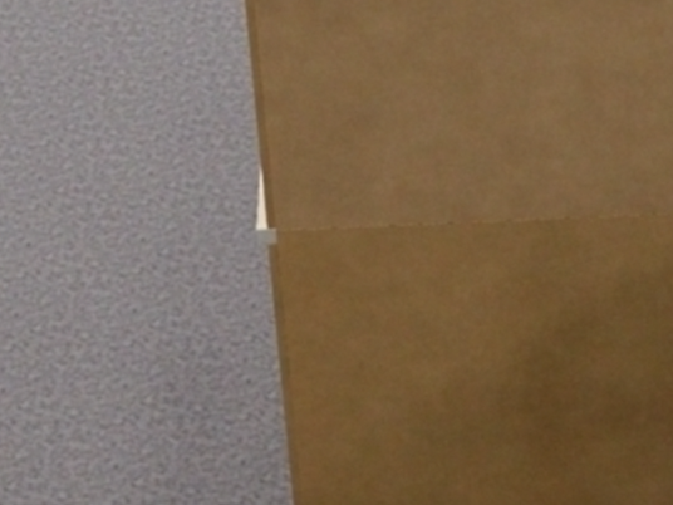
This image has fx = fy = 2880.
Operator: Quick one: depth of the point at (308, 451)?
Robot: Around 3.05 meters
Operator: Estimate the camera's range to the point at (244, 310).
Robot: Around 3.83 meters
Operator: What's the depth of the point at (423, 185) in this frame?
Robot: Around 2.84 meters
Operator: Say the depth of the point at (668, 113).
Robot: Around 2.79 meters
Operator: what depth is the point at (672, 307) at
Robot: Around 2.93 meters
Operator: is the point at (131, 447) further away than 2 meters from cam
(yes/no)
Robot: Yes
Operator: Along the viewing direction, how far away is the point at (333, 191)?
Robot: Around 2.85 meters
